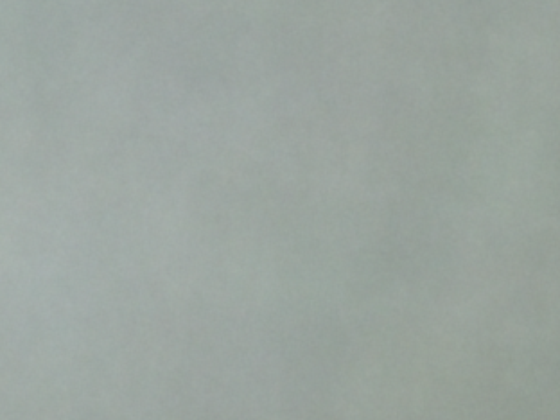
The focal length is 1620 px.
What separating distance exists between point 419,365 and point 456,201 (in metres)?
0.017

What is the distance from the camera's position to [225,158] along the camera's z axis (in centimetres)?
17.0

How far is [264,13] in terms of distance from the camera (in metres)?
0.169

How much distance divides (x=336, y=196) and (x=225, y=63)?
0.019 m

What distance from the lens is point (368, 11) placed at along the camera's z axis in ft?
0.546

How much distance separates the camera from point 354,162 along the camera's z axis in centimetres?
16.6

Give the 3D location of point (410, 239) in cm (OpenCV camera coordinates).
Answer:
(1.3, 0.3, 16.4)

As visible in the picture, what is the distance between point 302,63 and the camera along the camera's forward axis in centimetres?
16.8

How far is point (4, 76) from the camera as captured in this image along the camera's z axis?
17.8cm

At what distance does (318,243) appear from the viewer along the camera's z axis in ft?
0.546

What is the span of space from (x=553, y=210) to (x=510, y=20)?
1.9 cm

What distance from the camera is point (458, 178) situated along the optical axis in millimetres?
163

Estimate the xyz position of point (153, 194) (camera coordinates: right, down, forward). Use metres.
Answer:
(-0.013, -0.002, 0.172)

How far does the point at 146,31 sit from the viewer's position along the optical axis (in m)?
0.173

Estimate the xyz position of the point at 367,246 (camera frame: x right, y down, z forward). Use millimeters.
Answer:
(9, 4, 165)
